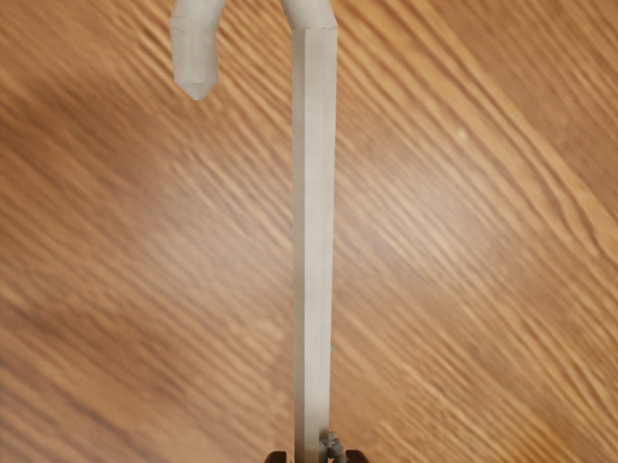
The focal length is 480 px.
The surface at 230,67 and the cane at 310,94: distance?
Around 9.9 cm, point to point.
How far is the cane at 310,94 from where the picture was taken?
About 6.3 cm from the camera.
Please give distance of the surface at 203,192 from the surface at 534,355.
They're about 13.9 cm apart.
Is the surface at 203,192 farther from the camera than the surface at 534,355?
No.
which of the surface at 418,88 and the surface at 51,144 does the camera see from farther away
That's the surface at 418,88.
